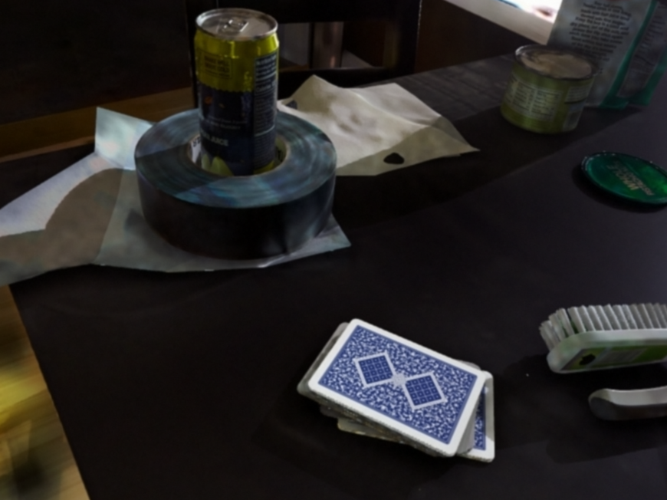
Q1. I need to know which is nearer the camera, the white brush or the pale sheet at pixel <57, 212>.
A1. white brush

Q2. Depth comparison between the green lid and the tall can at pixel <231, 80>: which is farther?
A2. green lid

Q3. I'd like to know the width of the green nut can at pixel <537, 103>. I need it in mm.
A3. 80

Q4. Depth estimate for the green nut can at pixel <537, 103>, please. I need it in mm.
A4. 619

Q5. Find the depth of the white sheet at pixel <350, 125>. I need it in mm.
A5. 608

